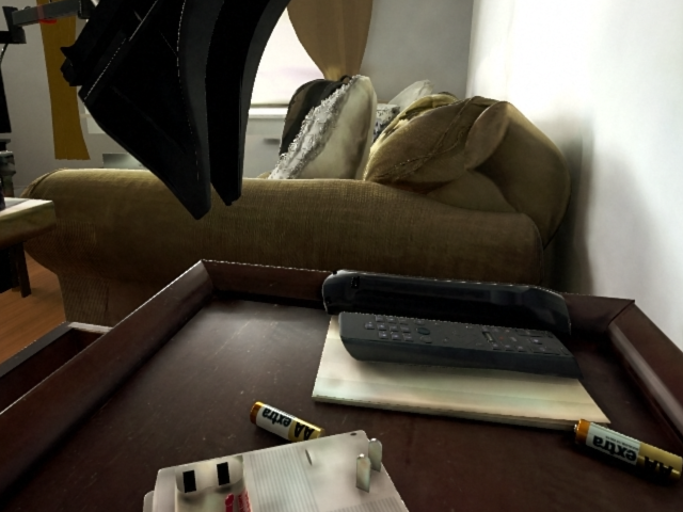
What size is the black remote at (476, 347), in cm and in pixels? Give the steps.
Actual span: about 17.1 cm
Endpoints: (339, 335), (573, 356)
Span in pixels = sqrt((573 - 339)^2 + (356 - 335)^2) = 235 px
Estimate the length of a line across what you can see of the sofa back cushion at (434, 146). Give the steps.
Actual span: about 12.5 cm
Endpoints: (419, 116), (452, 182)
Span in pixels = sqrt((452 - 419)^2 + (182 - 116)^2) = 74 px
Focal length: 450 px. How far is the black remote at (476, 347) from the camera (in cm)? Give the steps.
Depth = focal length * actual span / span in pixels = 450 * 17.1 / 235 = 32.7 cm
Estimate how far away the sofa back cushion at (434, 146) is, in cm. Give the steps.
Depth = focal length * actual span / span in pixels = 450 * 12.5 / 74 = 76.0 cm
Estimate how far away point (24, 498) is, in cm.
24.4
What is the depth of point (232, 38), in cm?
23.8
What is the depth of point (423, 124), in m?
0.724
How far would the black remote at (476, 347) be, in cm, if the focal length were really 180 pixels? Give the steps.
Depth = focal length * actual span / span in pixels = 180 * 17.1 / 235 = 13.1 cm
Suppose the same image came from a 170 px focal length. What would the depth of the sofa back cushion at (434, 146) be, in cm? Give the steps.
Depth = focal length * actual span / span in pixels = 170 * 12.5 / 74 = 28.7 cm
